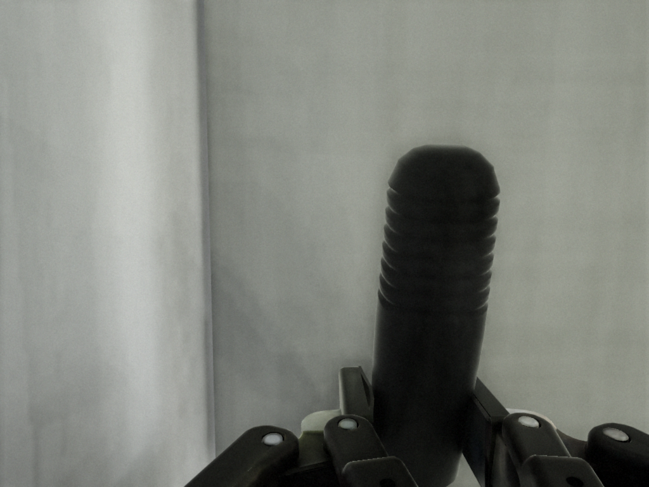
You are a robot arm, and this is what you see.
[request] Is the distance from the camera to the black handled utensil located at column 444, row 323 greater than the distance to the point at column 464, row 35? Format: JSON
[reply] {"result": false}
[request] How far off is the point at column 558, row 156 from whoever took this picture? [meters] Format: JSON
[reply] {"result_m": 0.171}
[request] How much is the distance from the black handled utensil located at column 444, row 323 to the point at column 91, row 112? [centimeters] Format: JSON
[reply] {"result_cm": 9.4}
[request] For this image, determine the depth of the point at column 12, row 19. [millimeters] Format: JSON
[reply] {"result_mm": 67}
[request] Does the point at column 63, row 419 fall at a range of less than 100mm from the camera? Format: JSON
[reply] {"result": true}
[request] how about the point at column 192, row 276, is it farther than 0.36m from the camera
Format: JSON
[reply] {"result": false}
